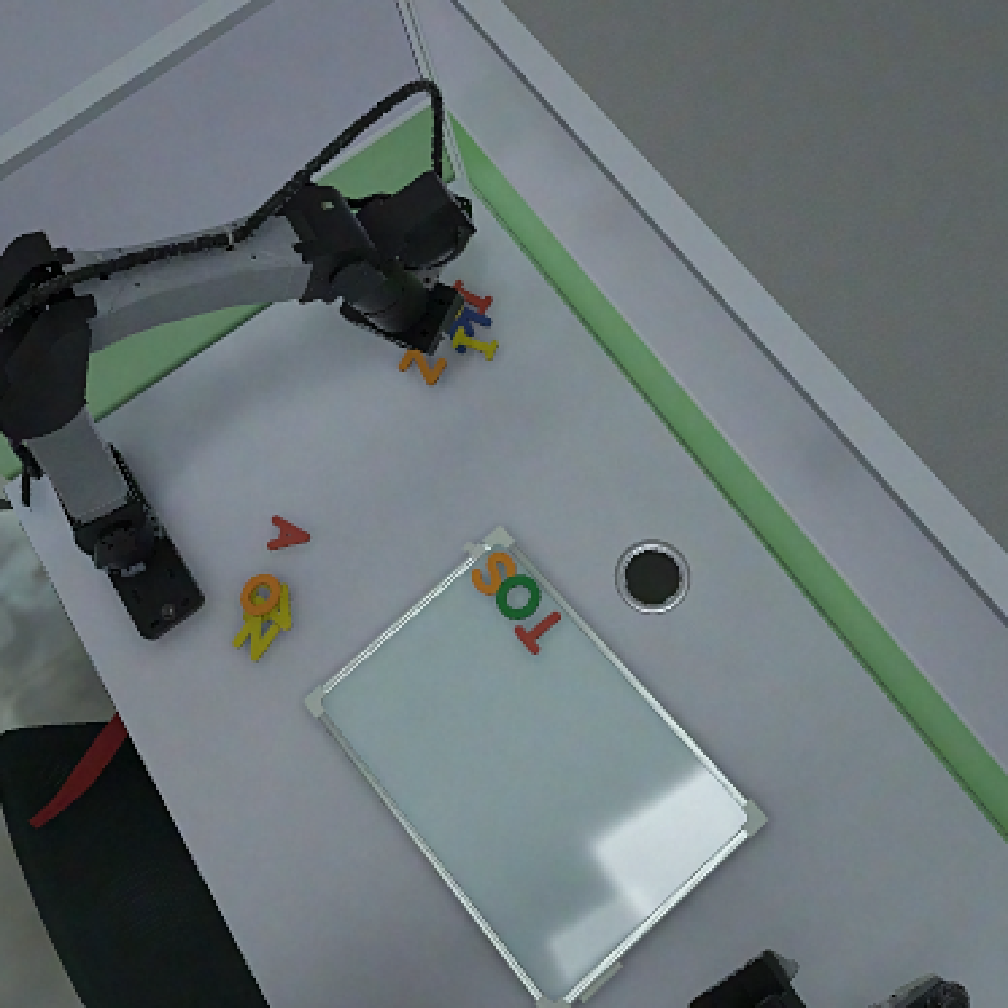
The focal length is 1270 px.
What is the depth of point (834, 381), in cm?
79.4
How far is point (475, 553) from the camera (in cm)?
120.0
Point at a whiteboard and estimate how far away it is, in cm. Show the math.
Position in the image: (516, 799)
Endpoints: (389, 625), (660, 920)
Size in the image = √((660 − 389)² + (920 − 625)²) = 401 px
Actual size ≈ 34.4 cm
Depth = focal length × actual size ÷ size in the image = 1270 × 34.4 ÷ 401 = 108.9 cm
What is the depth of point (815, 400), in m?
0.791
